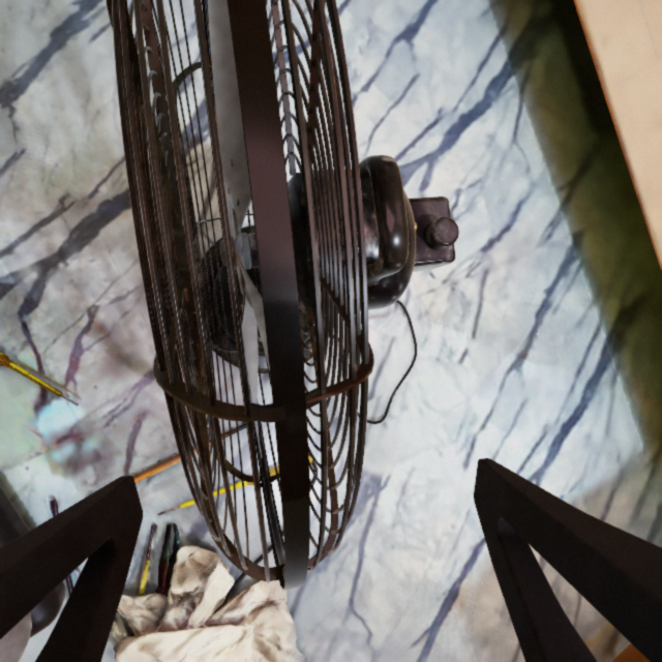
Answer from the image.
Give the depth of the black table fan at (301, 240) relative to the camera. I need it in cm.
Roughly 29.7 cm.
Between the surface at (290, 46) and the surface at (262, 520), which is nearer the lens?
The surface at (290, 46) is in front.
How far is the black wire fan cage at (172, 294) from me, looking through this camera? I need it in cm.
Roughly 13.4 cm.
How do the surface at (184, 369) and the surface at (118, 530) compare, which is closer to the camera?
I'd say the surface at (118, 530).
